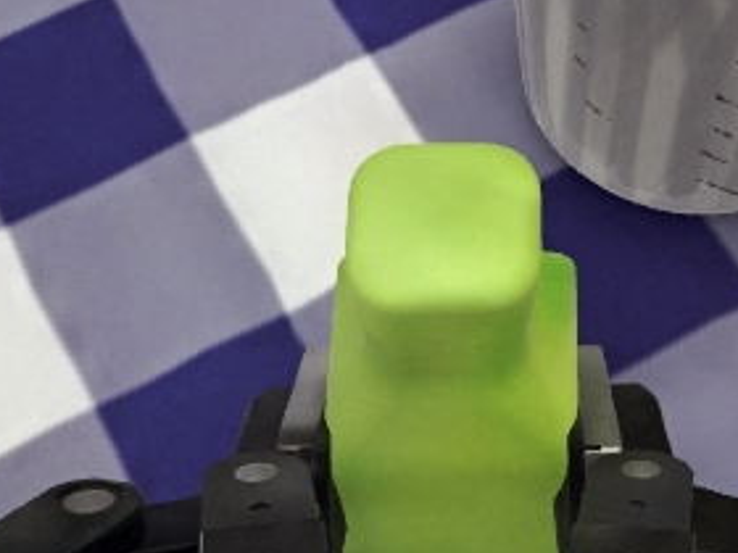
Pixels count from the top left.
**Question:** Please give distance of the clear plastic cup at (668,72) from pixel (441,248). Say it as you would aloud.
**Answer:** Ninety-eight millimetres

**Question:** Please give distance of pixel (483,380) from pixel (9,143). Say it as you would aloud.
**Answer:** One hundred sixty-five millimetres

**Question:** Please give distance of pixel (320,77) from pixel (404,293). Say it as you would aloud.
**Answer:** One hundred sixty-four millimetres

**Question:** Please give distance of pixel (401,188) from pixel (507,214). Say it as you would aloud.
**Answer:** Twelve millimetres

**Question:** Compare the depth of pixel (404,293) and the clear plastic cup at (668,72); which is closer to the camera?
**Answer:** Pixel (404,293)

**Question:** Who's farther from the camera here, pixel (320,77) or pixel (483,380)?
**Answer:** Pixel (320,77)

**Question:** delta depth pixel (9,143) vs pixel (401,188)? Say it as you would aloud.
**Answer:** One hundred fifty millimetres

